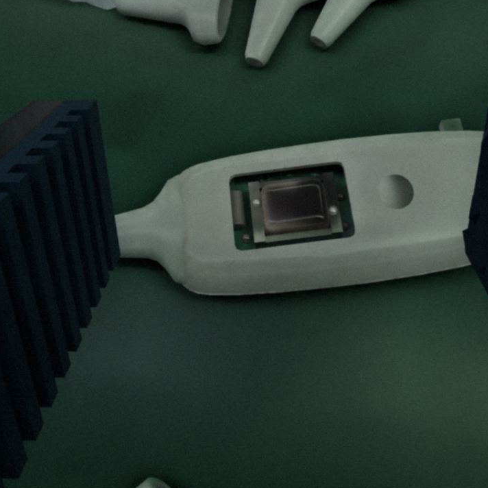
left or right of the gripper, point (103, 103)?
Answer:
left
Distance from the end of the fingers to point (1, 88), please. Round it.
Answer:
0.12 m
Ignoring left-right and up-down, how far ahead of the fingers along the approach axis is point (103, 103)? Round it.
Answer:
0.08 m
